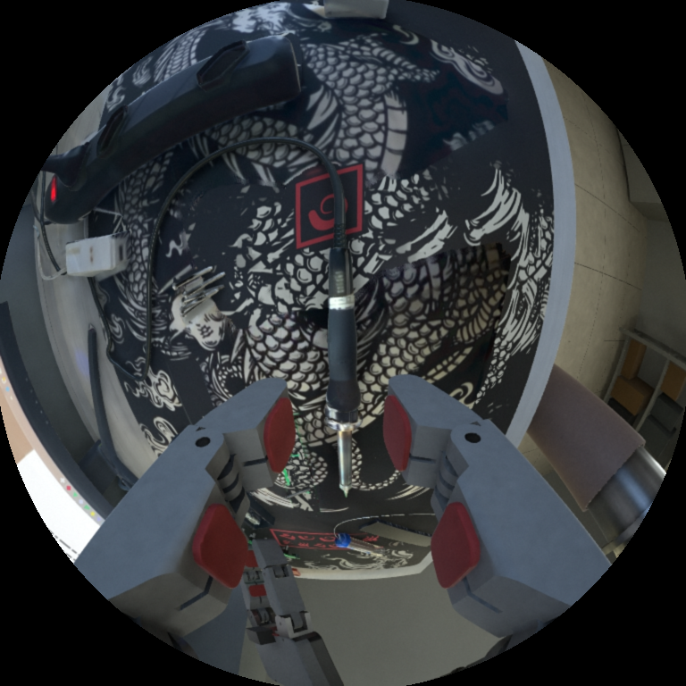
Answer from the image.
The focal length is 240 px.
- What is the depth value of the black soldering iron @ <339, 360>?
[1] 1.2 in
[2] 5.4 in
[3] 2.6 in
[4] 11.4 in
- 2
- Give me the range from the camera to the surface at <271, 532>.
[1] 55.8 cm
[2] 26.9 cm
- 2
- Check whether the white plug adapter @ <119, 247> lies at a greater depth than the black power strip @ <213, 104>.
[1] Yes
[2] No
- 1
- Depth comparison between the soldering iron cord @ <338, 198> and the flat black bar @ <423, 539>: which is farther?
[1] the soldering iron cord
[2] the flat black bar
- 2
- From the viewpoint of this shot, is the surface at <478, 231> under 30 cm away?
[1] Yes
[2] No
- 1
